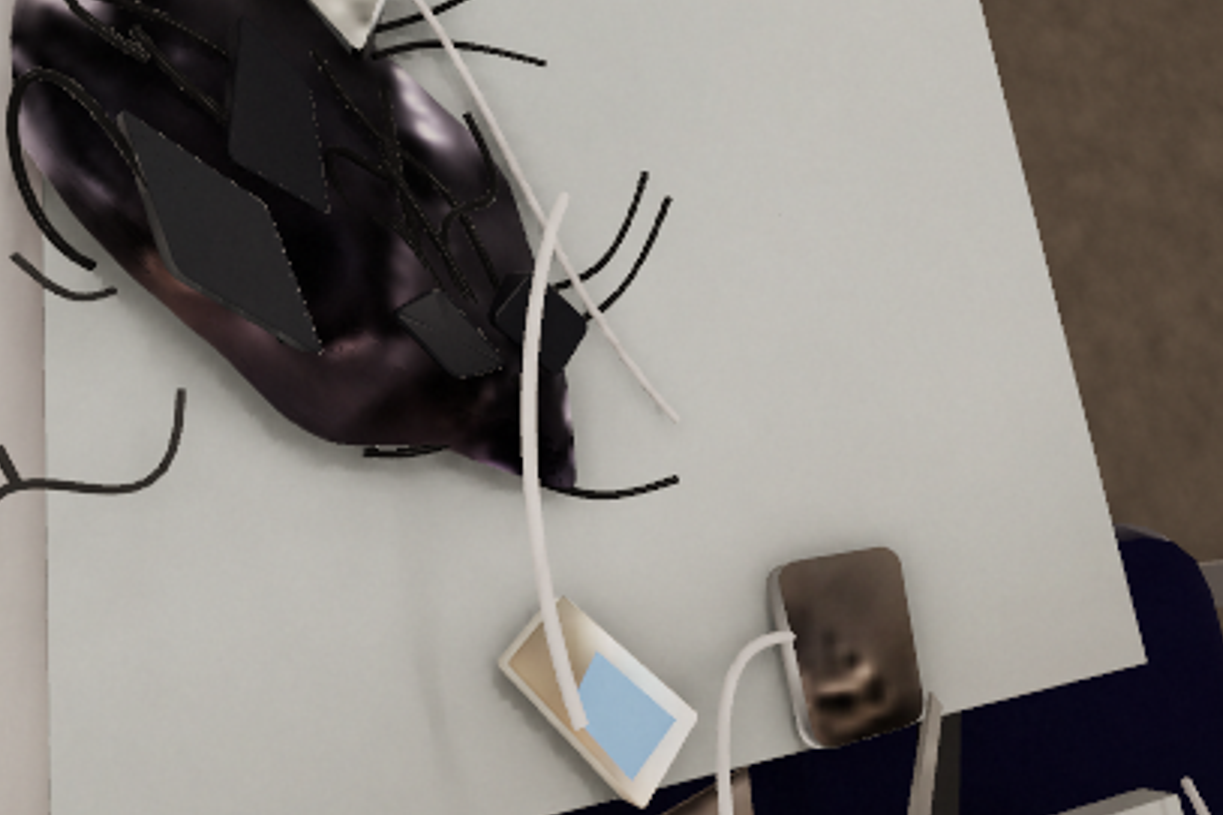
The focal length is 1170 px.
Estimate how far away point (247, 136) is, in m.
0.362
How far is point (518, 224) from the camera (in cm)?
45.0
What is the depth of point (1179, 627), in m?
0.658
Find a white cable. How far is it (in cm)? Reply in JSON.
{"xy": [530, 329], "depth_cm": 33.3}
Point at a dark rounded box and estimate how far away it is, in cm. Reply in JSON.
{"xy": [830, 675], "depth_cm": 42.7}
